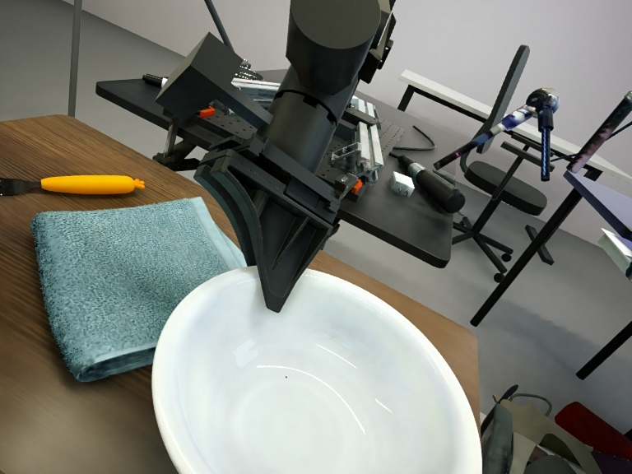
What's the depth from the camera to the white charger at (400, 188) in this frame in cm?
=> Approximately 68.4cm
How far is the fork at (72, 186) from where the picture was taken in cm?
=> Approximately 41.3cm
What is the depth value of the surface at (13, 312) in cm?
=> Approximately 28.7cm
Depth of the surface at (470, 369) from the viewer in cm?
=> Approximately 42.3cm
